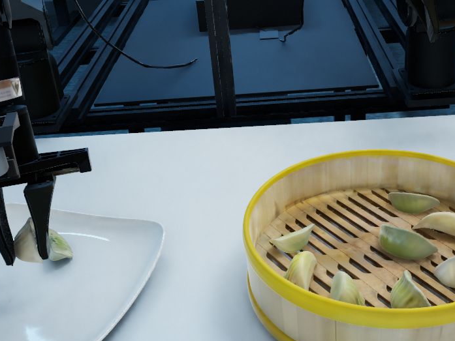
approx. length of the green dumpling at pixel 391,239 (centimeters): 5.3
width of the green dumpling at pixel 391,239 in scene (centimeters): 2.7
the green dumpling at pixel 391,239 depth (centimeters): 58.4
